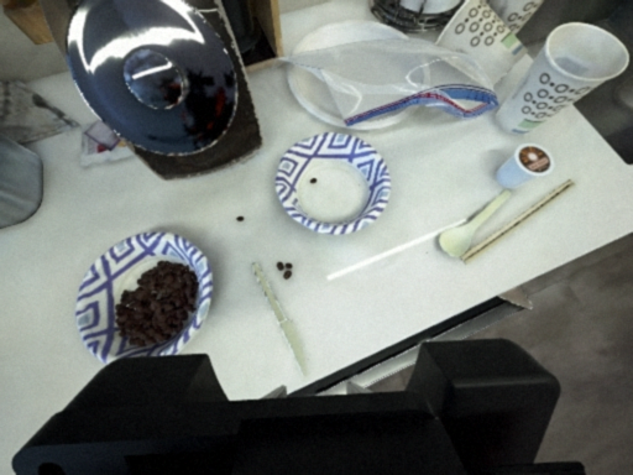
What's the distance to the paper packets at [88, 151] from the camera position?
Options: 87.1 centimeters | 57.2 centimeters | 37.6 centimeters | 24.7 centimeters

37.6 centimeters

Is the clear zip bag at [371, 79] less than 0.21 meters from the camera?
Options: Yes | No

No

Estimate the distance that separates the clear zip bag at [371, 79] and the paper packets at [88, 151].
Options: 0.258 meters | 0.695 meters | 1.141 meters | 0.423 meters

0.423 meters

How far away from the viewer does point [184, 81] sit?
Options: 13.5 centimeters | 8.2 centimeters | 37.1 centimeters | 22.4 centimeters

22.4 centimeters

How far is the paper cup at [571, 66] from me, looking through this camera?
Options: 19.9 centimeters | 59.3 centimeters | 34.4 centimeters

34.4 centimeters

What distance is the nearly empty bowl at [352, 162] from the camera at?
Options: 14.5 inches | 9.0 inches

14.5 inches

